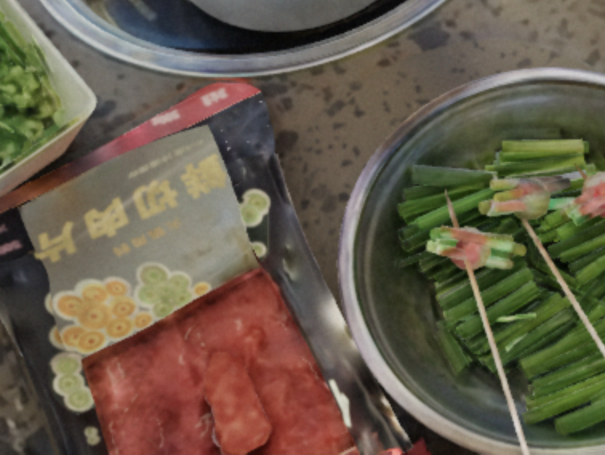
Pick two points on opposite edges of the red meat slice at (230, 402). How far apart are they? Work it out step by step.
Real size ≈ 2.5 cm
Opposite edges: (211, 411), (255, 392)
Size in pixels = √((255 − 211)² + (411 − 392)²) = 48 px
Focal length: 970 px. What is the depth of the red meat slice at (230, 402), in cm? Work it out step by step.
Depth = focal length × real size / size in pixels = 970 × 2.5 / 48 = 50.5 cm
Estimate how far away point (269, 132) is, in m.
0.599
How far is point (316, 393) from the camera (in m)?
0.499
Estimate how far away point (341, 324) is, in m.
0.509
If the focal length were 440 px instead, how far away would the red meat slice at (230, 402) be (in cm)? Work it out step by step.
Depth = focal length × real size / size in pixels = 440 × 2.5 / 48 = 22.9 cm
